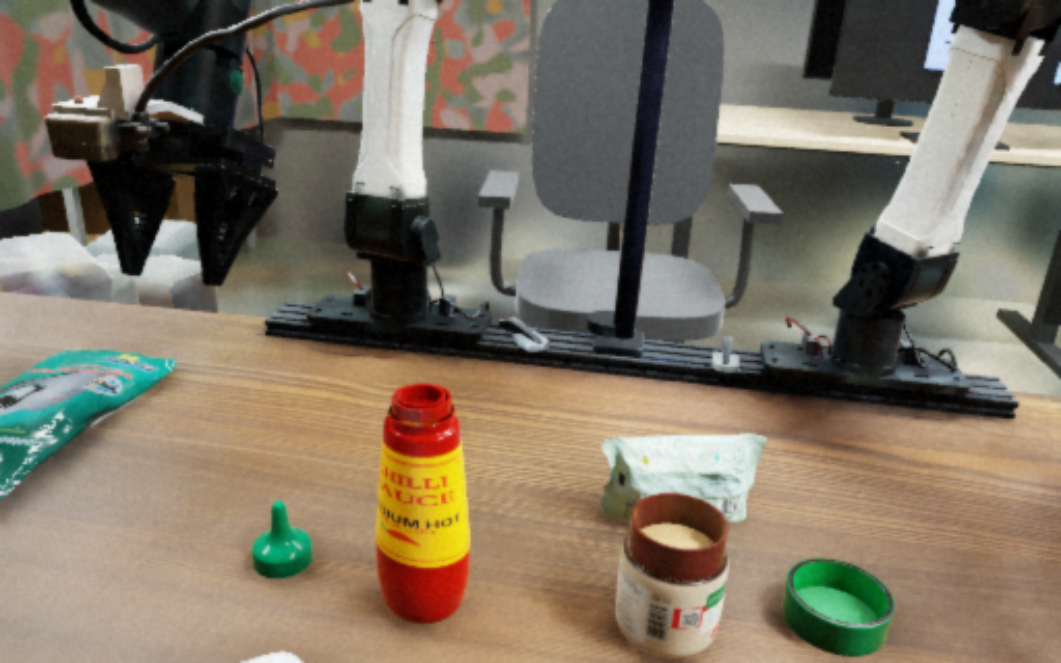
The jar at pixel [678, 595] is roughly 0.063m across.
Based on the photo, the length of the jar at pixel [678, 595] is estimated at 0.100m.
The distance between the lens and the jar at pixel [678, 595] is 0.487m.
